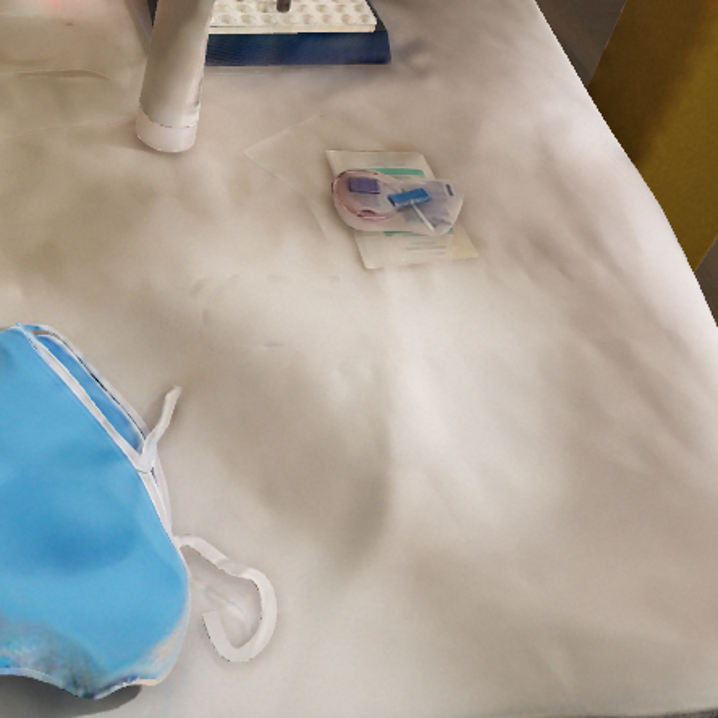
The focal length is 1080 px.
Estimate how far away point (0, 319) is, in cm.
61.6
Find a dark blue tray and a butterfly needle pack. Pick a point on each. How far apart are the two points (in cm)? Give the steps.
Dark blue tray: pixel (338, 50), depth ≈ 84.1 cm
Butterfly needle pack: pixel (409, 211), depth ≈ 72.4 cm
Gap in the image plane ≈ 14.6 cm
Depth gap = 84.1 - 72.4 = 11.7 cm
Straight-line distance = √(gap in the image plane² + depth gap²) = √(14.6² + 11.7²) = 18.7 cm
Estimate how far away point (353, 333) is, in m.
0.651
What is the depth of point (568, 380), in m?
0.652
